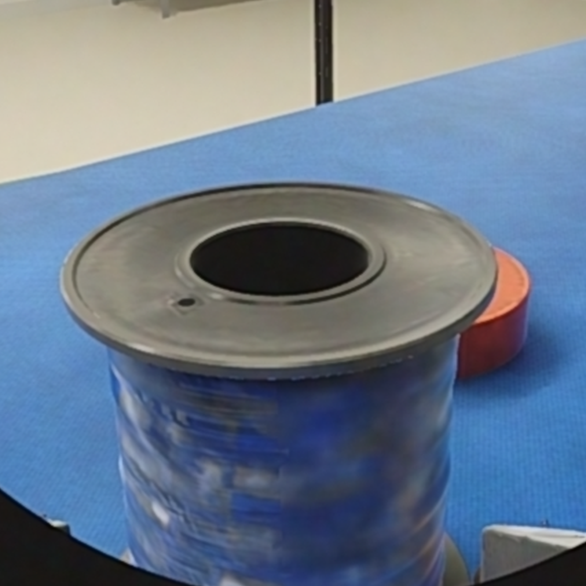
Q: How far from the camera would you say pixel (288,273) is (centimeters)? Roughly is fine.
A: 21 cm
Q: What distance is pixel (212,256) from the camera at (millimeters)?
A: 203 mm
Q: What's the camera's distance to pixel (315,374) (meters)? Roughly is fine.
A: 0.16 m
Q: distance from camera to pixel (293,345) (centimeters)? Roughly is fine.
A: 16 cm
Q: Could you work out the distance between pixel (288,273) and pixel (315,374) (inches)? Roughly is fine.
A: 2 in
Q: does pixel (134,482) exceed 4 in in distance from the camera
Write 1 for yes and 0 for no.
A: 1
